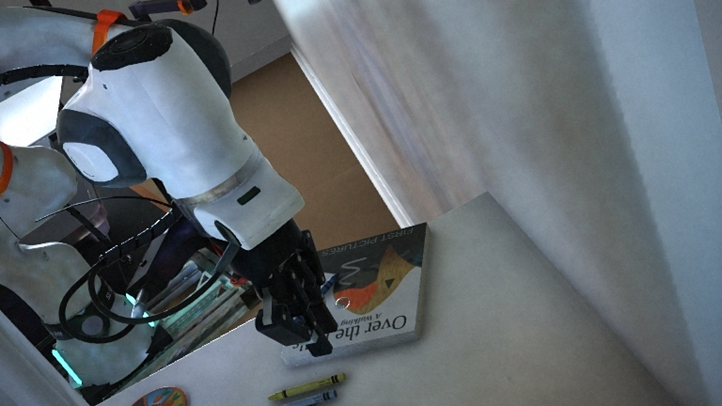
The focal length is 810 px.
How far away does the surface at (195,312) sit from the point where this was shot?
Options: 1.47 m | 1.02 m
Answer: 1.47 m
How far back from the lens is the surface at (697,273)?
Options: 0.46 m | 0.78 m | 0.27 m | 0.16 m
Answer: 0.46 m
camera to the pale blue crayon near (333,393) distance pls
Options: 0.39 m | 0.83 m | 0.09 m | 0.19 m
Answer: 0.83 m
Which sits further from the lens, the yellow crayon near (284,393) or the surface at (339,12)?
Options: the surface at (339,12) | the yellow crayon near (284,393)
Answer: the surface at (339,12)
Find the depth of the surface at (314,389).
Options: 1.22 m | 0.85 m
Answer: 0.85 m
